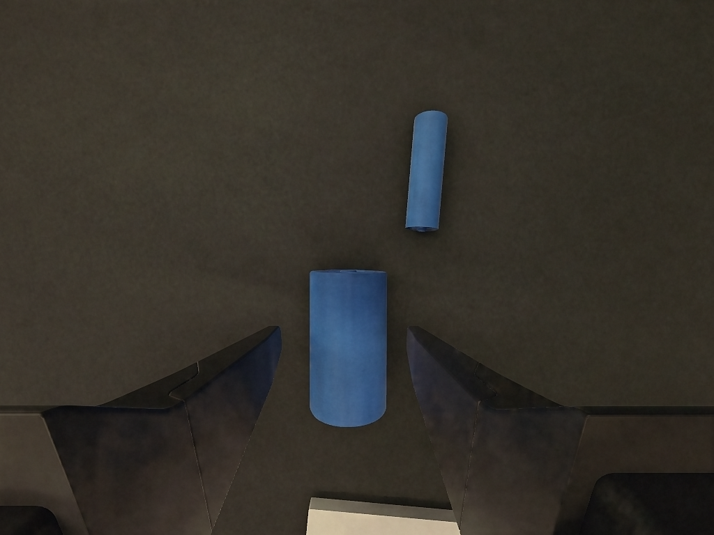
the large blue cylinder at (x=362, y=396) depth from viewpoint = 4.0 inches
sensor-to-thin blue rod at (x=427, y=175) distance = 4.6 inches
the spot at pixel (x=365, y=226) to the thin blue rod at (x=427, y=175) dist = 1.4 inches
